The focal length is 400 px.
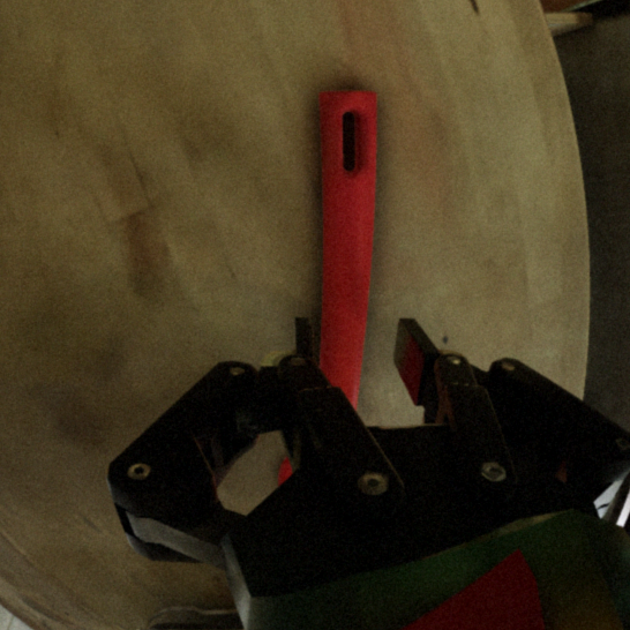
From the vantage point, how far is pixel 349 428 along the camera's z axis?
87mm

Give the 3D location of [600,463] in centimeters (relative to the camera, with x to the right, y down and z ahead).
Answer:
(7.2, 3.6, 7.9)

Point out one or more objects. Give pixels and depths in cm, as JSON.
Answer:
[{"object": "red spatula", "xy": [342, 244], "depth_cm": 16.7}]

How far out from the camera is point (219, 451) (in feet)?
0.34

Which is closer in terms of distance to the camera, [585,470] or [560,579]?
[560,579]

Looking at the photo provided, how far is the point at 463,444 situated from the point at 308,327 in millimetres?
84

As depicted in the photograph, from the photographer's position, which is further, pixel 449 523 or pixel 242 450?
pixel 242 450

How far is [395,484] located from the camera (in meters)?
0.07

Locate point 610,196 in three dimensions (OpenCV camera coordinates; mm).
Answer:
(277, -110, 295)

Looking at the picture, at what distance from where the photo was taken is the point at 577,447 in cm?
8.6

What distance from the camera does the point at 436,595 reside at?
0.03 metres

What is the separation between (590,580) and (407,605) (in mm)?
20

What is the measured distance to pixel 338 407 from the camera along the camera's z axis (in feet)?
0.31

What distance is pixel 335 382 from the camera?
0.633ft

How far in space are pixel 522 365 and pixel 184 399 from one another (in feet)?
0.35

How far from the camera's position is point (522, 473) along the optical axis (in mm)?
81

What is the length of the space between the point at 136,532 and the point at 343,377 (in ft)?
0.43

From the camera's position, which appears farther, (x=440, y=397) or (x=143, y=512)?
(x=440, y=397)
